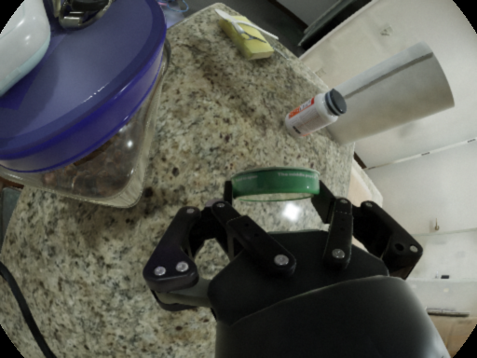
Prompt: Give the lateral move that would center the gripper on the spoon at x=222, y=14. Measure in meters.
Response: 0.063 meters to the left

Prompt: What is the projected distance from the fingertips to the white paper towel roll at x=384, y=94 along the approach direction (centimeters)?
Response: Approx. 13.4 centimeters

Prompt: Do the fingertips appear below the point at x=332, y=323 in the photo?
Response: No

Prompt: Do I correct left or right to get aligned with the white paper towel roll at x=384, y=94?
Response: Right

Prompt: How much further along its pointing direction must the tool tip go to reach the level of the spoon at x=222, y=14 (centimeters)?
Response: Approx. 23.4 centimeters

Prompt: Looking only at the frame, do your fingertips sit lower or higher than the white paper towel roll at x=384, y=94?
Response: Lower

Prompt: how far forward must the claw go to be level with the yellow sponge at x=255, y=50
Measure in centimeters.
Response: Approx. 21.9 centimeters

